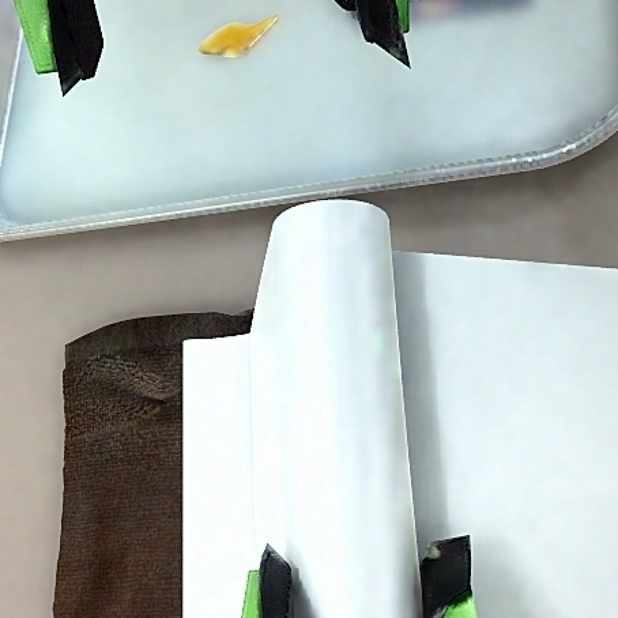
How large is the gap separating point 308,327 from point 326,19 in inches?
9.89

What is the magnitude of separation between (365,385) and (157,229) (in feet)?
0.829

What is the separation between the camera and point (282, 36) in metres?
0.381

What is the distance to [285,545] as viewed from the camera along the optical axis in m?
0.158

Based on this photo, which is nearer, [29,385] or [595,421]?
[595,421]

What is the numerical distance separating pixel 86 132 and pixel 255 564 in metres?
0.268

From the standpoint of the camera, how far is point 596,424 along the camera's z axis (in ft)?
0.640

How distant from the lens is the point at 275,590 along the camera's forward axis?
0.143 meters

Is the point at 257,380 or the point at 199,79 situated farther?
the point at 199,79

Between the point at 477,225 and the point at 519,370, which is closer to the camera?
the point at 519,370

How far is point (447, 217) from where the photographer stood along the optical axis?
322 mm

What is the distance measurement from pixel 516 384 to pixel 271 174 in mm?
201

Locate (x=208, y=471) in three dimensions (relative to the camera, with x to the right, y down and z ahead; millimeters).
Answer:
(-31, 51, 254)

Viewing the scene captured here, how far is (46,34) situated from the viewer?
0.130 m

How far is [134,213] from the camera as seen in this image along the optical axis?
1.174 ft

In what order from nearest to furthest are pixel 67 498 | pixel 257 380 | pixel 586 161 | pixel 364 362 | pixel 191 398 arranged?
pixel 364 362, pixel 257 380, pixel 191 398, pixel 586 161, pixel 67 498

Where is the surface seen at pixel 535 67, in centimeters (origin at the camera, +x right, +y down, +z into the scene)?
(8.9, -9.5, 31.9)

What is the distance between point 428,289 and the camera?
19.0 cm

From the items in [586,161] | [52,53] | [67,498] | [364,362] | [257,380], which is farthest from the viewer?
[67,498]

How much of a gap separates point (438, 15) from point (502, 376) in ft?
0.686

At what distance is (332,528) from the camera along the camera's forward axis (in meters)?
0.148

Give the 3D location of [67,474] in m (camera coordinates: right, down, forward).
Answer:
(-0.108, 0.074, 0.365)

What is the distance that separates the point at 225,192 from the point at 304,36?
0.081 meters
